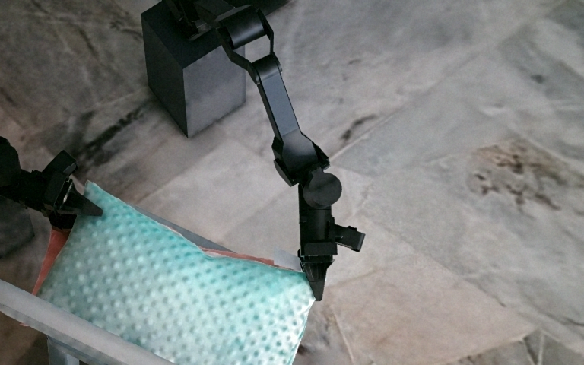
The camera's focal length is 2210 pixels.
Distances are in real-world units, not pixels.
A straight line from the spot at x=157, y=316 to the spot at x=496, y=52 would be 1.09 metres long.
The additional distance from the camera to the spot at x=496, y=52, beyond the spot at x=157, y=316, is 0.74 metres.
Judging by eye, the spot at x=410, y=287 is 4.26 metres from the camera.
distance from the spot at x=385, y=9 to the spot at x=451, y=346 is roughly 0.73 metres
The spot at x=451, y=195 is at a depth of 4.34 metres.
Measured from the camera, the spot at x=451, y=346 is 4.21 metres away.
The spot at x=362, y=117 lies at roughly 4.40 metres from the camera.
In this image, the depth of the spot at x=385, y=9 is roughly 4.49 metres.
